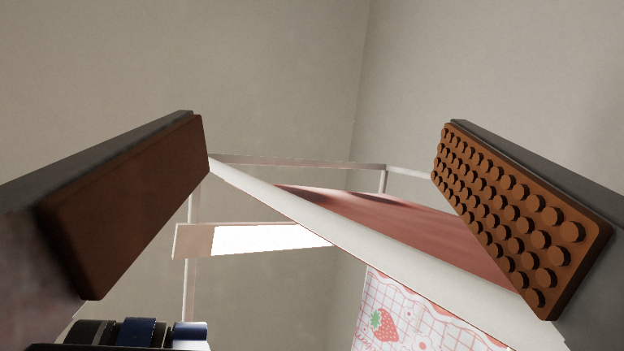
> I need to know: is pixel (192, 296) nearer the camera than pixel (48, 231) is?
no
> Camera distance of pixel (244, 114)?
about 6.0 feet
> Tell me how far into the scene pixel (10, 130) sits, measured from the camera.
about 4.0 feet
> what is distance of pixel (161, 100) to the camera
about 5.1 feet
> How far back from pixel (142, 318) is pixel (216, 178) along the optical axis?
about 4.7 feet
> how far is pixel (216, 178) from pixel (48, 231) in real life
about 6.1 feet
